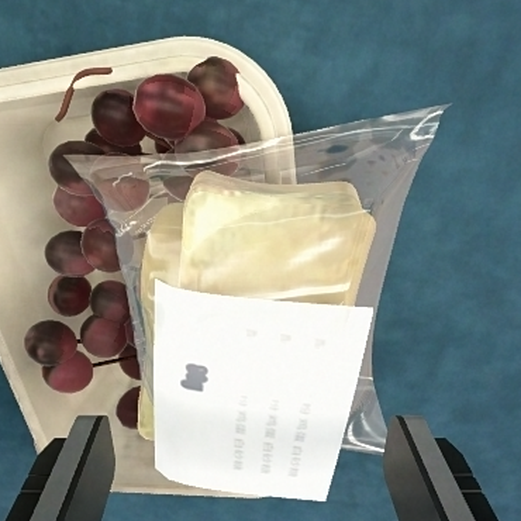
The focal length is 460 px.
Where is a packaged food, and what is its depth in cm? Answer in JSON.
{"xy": [272, 271], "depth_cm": 10.7}
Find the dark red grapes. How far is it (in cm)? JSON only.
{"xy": [165, 107], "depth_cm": 11.7}
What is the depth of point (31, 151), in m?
0.191
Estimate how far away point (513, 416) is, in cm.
23.8
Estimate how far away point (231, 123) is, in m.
0.187
